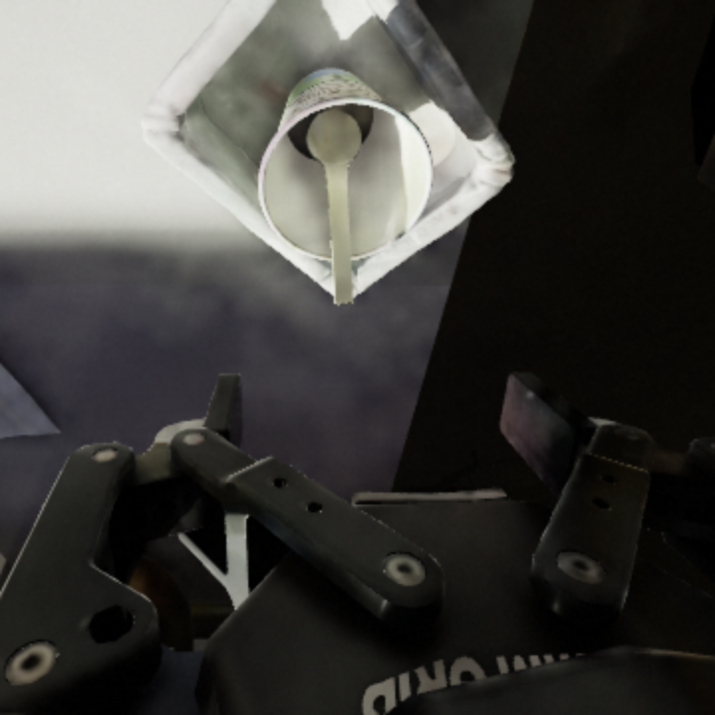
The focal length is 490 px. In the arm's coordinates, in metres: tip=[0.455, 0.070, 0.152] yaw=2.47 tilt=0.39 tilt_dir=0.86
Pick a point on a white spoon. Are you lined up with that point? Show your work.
White spoon: at (332, 143)
Going straight down, the gripper lands at: (330, 175)
Offset right in the picture ≈ 0.005 m
Offset up in the picture ≈ 0.004 m
Picture right, in the arm's axes = (cos(yaw), sin(yaw)) = (cos(2.47), sin(2.47)) = (-0.783, 0.622)
Picture up, in the arm's axes = (-sin(yaw), cos(yaw)) = (-0.622, -0.783)
Move = offset right × picture right + offset up × picture up = 0.005 × (-0.783, 0.622) + 0.004 × (-0.622, -0.783) = (-0.006, 0.000) m
Goal = tip + move = (0.455, 0.070) + (-0.006, 0.000) = (0.449, 0.070) m
Length of the move = √((-0.006)² + 0.000²) = 0.006 m
Lined up (within 0.02 m)? 0.006 < 0.02, so yes
